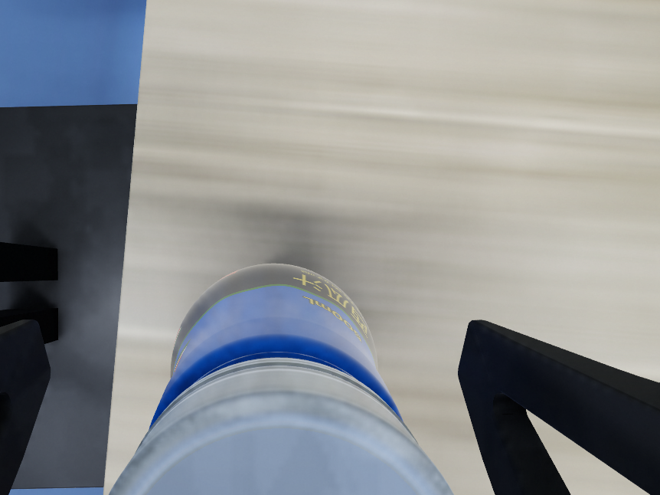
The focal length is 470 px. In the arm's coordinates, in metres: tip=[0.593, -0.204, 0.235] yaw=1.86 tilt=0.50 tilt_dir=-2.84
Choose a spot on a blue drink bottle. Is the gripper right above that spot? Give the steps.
Blue drink bottle: pixel (283, 306)
Where the gripper would land: (264, 300)
Gap right in the picture ≈ 0.006 m
Gap up in the picture ≈ 0.007 m
Picture right, in the arm's axes = (cos(yaw), sin(yaw)) = (cos(1.86), sin(1.86)) = (-0.285, 0.958)
Picture up, in the arm's axes = (-sin(yaw), cos(yaw)) = (-0.958, -0.285)
Move = gap right · picture right + gap up · picture up = 0.006 · (-0.285, 0.958) + 0.007 · (-0.958, -0.285) = (-0.008, 0.004) m
Target = tip + move = (0.593, -0.204) + (-0.008, 0.004) = (0.585, -0.200) m
Distance to move = √((-0.008)² + 0.004²) = 0.009 m
Lined up (within 0.02 m)? 0.009 < 0.02, so yes
